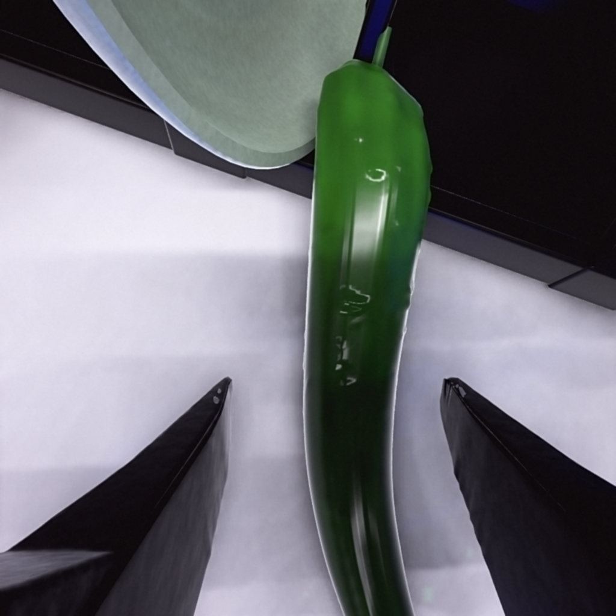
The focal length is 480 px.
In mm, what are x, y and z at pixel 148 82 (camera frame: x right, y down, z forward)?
(-23, -32, 69)

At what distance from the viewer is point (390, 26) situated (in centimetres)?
12.1

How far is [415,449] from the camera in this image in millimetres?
149

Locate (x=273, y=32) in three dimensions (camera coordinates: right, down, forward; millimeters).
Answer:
(-10, -81, 141)

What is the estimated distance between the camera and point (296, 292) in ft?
0.51

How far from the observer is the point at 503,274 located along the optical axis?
16.8cm

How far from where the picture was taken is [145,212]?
0.16 metres

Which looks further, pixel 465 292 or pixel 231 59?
pixel 465 292

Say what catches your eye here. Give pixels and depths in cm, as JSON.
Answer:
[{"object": "green vegetable", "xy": [375, 255], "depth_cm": 11.8}]

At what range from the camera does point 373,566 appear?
119mm

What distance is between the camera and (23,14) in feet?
0.53

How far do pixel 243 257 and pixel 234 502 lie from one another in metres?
0.07

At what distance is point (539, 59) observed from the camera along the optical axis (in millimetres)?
186

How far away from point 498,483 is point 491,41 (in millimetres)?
169

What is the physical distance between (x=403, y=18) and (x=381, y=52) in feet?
0.26

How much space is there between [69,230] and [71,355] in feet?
0.13

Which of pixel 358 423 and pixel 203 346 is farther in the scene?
pixel 203 346

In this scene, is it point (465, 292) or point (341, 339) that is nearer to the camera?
point (341, 339)
